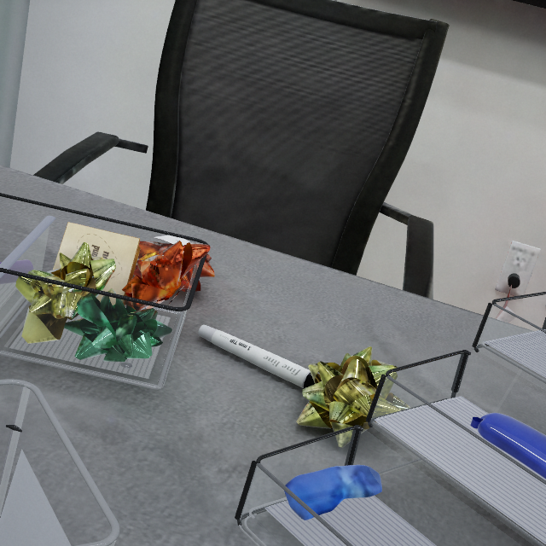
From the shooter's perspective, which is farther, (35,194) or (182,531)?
(35,194)

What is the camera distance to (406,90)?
1400 millimetres

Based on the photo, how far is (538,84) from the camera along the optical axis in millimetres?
1817

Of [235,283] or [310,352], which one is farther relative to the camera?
[235,283]

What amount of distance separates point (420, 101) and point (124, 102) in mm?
908

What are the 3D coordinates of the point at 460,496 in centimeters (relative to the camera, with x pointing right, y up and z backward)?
(10.4, -12.4, -48.0)

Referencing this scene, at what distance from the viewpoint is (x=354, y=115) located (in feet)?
4.706

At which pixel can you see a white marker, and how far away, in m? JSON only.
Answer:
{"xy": [252, 353], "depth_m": 0.566}

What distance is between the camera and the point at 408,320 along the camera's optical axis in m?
0.713

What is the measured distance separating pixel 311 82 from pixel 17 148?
1.022 meters

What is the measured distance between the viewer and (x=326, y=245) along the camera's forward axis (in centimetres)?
149.3

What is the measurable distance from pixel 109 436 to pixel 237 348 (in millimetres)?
136

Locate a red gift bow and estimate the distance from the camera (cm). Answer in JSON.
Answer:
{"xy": [166, 278], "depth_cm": 55.0}

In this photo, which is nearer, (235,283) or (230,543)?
(230,543)

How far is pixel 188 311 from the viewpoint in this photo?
0.627 m

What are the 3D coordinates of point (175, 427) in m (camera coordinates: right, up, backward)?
(-0.054, -0.085, -0.478)

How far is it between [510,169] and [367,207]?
58.7cm

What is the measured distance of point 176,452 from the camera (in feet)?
1.495

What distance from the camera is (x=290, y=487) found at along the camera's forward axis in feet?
1.387
